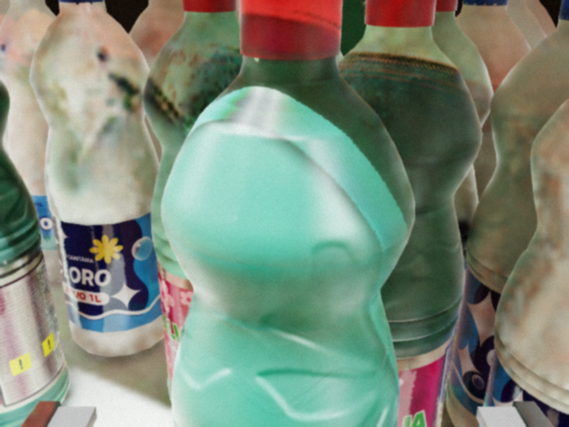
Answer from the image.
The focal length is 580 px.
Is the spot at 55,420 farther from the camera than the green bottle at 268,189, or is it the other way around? green bottle at 268,189
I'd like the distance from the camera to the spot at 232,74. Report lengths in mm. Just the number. 275
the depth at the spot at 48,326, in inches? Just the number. 13.8
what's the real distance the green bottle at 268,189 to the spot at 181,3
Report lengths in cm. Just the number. 31.5
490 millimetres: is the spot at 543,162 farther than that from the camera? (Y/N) N
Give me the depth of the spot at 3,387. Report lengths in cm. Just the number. 33.1
